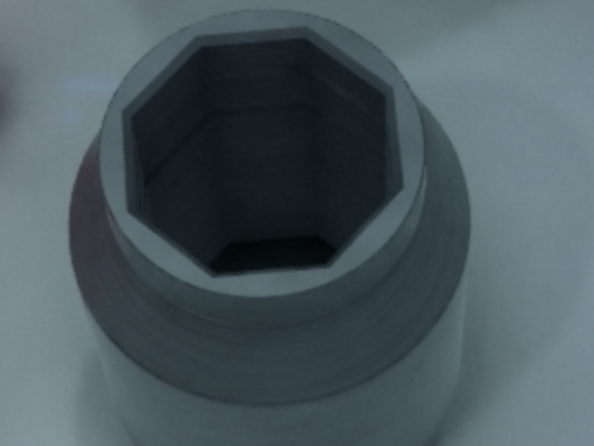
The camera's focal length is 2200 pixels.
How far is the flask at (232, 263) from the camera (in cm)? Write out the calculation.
Actual size ~ 5.0 cm
Edge pixels: (71, 263), (468, 263)
Size in the image = 468 - 71 = 397 px
Depth = focal length * actual size / size in the image = 2200 * 5.0 / 397 = 27.7 cm
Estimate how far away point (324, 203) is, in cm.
31.2
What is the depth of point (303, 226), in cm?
32.1
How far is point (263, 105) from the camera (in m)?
0.288
